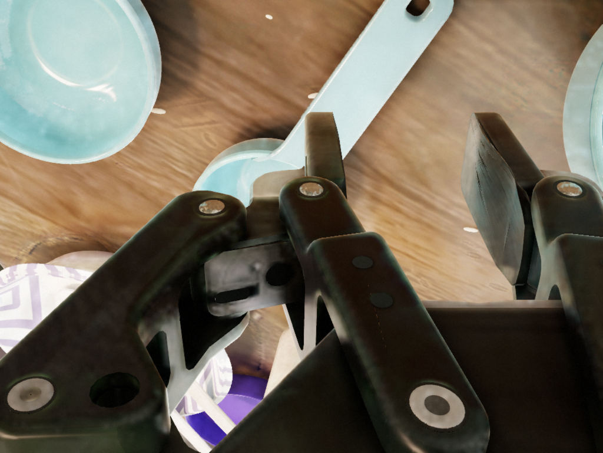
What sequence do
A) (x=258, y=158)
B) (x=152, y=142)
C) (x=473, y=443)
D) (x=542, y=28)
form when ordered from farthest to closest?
(x=152, y=142) > (x=258, y=158) > (x=542, y=28) > (x=473, y=443)

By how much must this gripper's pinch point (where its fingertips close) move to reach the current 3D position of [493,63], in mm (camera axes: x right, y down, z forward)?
(46, -39, 79)

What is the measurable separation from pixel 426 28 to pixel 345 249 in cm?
15.6

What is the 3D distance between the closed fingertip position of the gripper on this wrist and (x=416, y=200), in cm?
13.8

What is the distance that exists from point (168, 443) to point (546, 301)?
5.9 centimetres

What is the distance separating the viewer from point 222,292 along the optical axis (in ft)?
0.396

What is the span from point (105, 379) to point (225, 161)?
0.618ft

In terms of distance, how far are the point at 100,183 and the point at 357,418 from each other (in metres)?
0.282

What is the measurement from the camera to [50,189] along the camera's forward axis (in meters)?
0.349

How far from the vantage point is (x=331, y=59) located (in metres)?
0.261

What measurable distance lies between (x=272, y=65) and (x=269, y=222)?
6.15 inches

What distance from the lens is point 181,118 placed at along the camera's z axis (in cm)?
29.7

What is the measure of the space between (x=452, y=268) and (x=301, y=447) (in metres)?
0.266

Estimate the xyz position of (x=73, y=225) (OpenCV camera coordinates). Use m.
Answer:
(-0.124, 0.000, 0.367)

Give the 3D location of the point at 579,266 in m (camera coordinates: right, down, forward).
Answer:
(0.040, 0.006, 0.097)

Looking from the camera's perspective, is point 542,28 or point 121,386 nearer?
point 121,386

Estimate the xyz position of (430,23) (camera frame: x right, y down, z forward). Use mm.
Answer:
(44, -69, 232)

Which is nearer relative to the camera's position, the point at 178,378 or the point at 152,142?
the point at 178,378

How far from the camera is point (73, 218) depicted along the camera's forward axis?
14.27 inches

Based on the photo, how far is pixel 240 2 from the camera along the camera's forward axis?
0.822ft

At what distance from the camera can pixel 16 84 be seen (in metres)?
0.275

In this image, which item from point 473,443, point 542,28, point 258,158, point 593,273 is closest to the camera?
point 473,443

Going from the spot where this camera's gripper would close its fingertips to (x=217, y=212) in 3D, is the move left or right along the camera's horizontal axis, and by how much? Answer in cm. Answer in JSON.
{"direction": "left", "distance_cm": 3.9}

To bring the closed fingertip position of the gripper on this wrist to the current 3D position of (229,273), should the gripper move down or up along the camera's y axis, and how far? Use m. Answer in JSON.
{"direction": "down", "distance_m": 0.029}

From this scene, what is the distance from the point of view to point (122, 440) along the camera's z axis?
0.079 meters

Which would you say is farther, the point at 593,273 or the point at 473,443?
the point at 593,273

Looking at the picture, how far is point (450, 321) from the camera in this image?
0.316 feet
